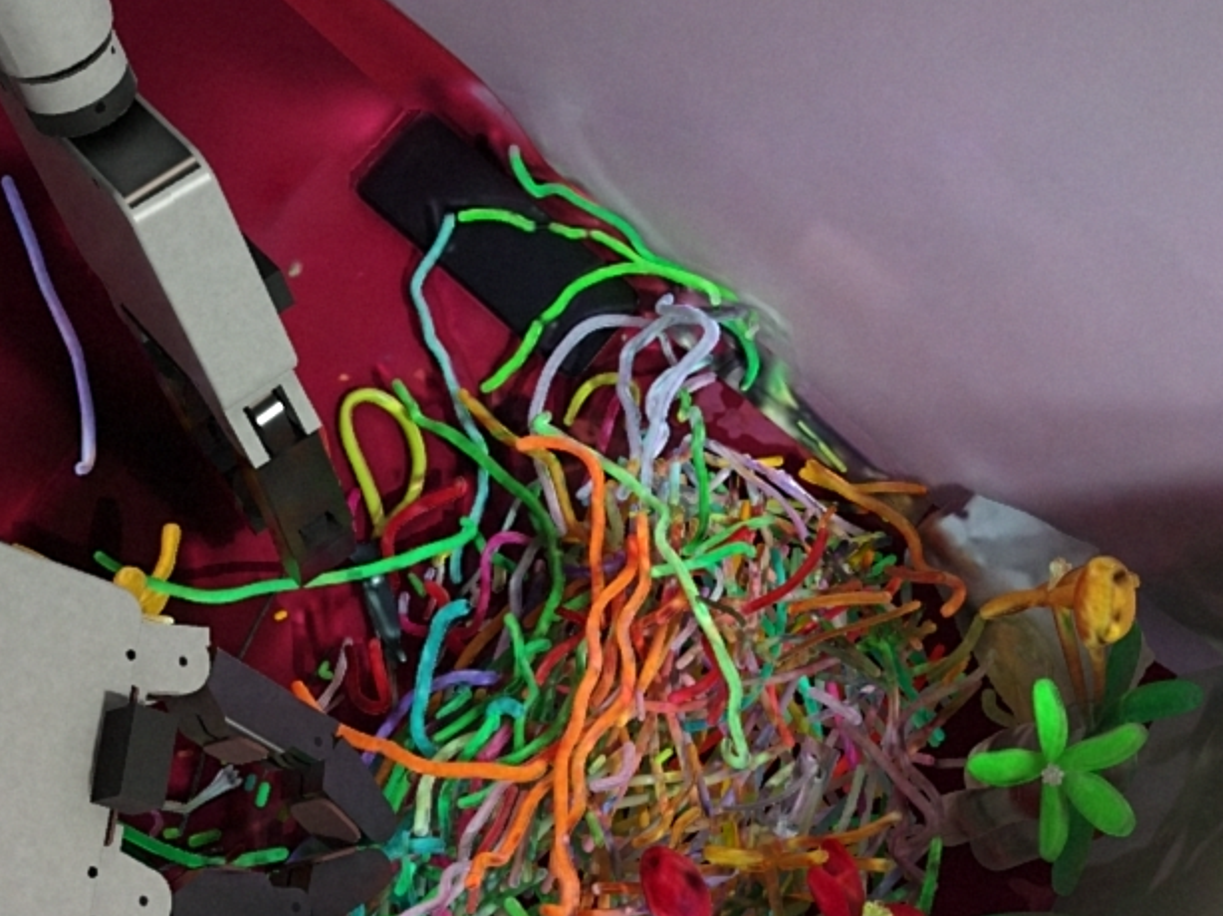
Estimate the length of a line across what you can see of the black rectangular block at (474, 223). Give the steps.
Physical size ≈ 13.2 cm
Endpoints: (386, 147), (559, 297)
Size in pixels = √((559 - 386)² + (297 - 147)²) = 229 px
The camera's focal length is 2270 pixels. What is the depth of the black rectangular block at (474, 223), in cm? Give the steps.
Distance = focal length · physical size / size in pixels = 2270 · 13.2 / 229 = 130.8 cm
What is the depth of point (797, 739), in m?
1.279
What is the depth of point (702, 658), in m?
1.211
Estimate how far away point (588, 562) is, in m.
1.205
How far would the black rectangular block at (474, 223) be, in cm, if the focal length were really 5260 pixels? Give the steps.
Distance = focal length · physical size / size in pixels = 5260 · 13.2 / 229 = 303.2 cm
